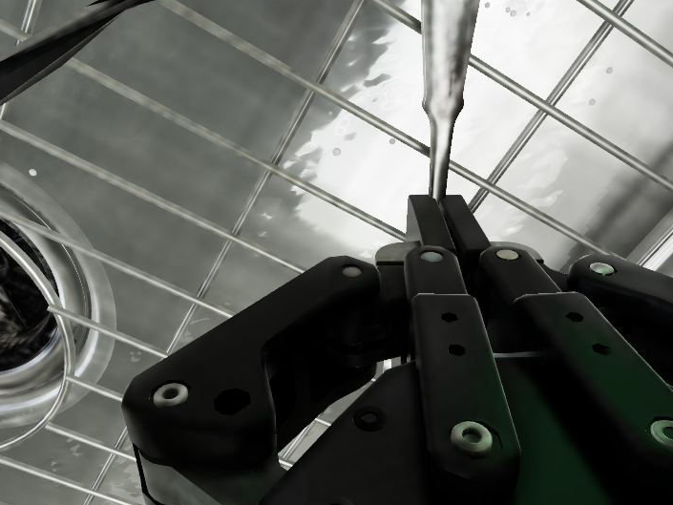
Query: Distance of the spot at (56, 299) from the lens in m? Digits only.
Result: 0.193
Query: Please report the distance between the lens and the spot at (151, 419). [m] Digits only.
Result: 0.082
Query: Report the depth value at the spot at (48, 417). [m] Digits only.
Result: 0.216
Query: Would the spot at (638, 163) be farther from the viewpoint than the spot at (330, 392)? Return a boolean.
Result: true
